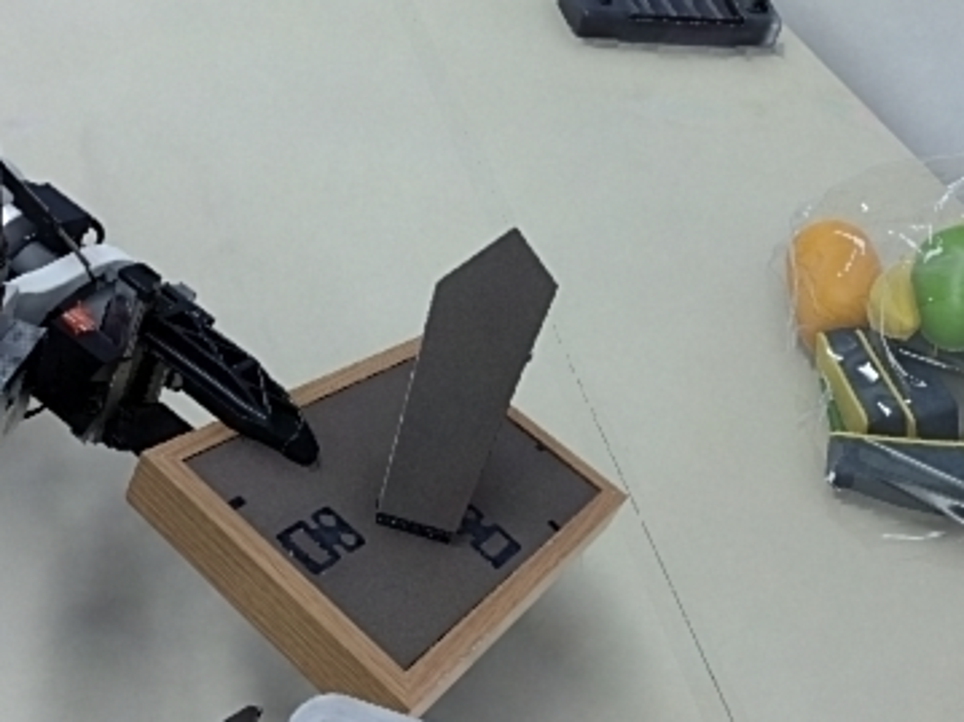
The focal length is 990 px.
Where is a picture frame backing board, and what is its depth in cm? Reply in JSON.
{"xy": [457, 471], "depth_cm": 35.7}
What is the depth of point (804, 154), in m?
0.849
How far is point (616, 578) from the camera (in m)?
0.497
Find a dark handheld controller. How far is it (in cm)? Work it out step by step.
Pixel: (723, 4)
Edge pixels: (556, 0), (781, 17)
Apparent size = sqrt((781 - 556)**2 + (17 - 0)**2) = 226 px
True size ~ 22.3 cm
Depth = focal length * true size / apparent size = 990 * 22.3 / 226 = 97.7 cm
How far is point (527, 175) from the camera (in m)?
0.756
